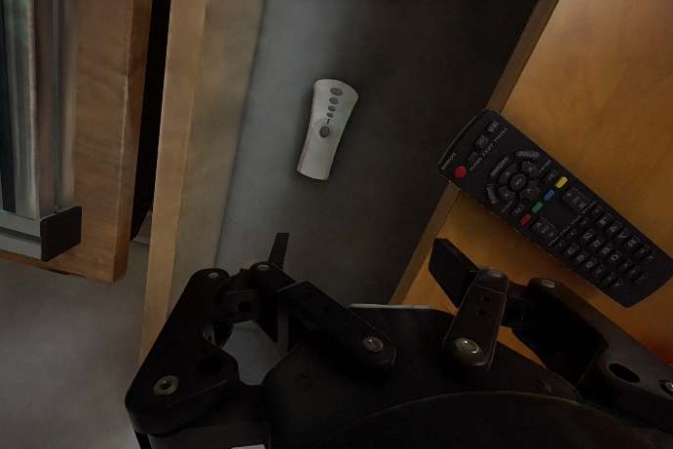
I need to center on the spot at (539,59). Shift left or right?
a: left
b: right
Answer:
b
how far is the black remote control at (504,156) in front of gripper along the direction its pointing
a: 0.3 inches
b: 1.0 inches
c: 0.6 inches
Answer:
b
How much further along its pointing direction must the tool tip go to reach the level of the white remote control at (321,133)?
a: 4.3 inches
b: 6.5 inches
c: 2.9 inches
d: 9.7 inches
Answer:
d
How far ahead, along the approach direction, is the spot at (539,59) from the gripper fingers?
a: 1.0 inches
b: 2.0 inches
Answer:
b
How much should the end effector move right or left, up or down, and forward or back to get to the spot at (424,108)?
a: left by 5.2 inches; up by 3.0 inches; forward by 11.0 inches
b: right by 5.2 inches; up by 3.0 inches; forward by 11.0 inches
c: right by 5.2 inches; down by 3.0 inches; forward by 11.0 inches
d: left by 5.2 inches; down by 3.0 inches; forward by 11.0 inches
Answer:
b
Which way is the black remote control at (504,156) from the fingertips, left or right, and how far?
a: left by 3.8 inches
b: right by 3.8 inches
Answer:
b
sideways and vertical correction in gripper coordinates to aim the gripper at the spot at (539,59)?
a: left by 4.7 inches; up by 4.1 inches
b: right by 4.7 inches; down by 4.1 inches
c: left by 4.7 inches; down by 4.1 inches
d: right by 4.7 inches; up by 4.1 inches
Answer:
d
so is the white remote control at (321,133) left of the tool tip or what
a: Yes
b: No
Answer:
a
